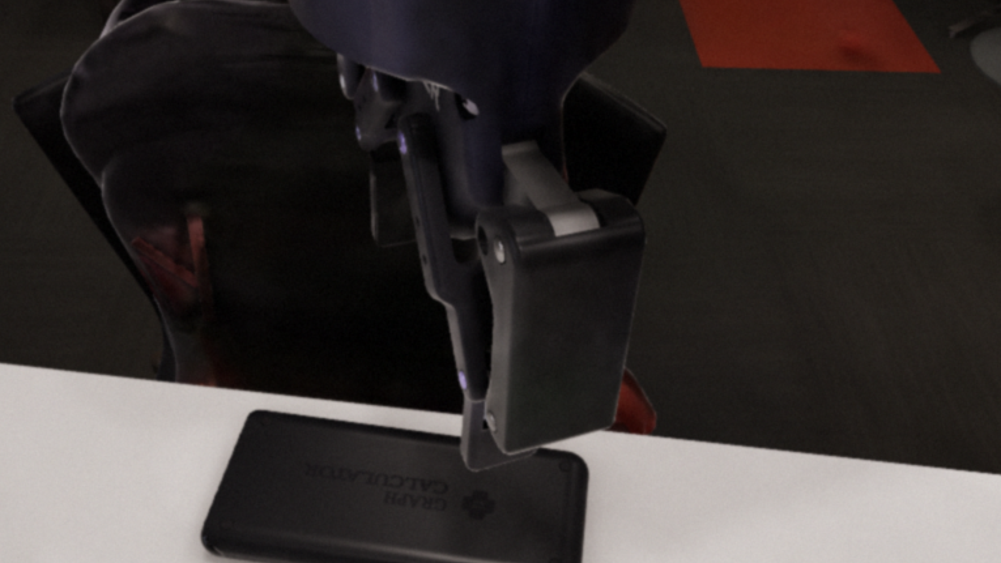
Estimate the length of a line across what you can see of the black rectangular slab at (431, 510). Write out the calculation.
Actual size ≈ 18.9 cm
Endpoints: (220, 481), (583, 532)
Apparent size = √((583 - 220)² + (532 - 481)²) = 367 px
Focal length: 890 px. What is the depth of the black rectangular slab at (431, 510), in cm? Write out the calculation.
Depth = focal length · actual size / apparent size = 890 · 18.9 / 367 = 45.8 cm
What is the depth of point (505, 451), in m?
0.195
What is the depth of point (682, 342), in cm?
156.0
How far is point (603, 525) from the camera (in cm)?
48.2
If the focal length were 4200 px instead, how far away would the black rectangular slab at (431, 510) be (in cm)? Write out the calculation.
Depth = focal length · actual size / apparent size = 4200 · 18.9 / 367 = 216.3 cm
